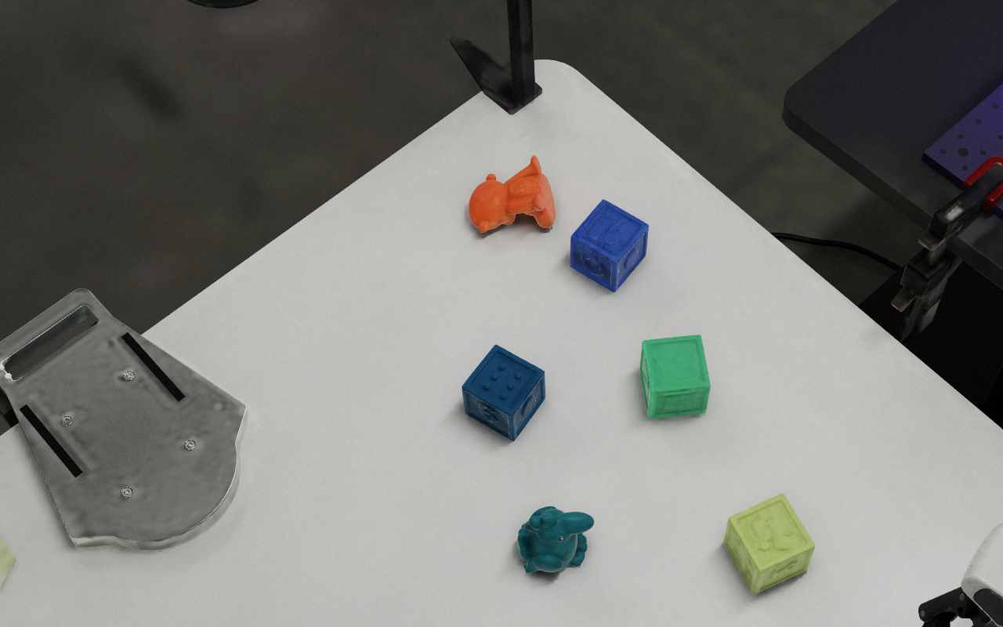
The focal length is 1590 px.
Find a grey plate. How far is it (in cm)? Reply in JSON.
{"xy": [88, 401], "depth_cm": 146.6}
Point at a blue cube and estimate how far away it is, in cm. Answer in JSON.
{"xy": [597, 255], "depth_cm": 150.2}
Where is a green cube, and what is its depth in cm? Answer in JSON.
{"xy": [664, 388], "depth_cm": 141.8}
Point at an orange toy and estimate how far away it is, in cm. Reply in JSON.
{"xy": [483, 212], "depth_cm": 155.2}
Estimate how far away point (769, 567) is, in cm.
132.9
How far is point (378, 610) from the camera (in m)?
1.376
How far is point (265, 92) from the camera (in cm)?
250.8
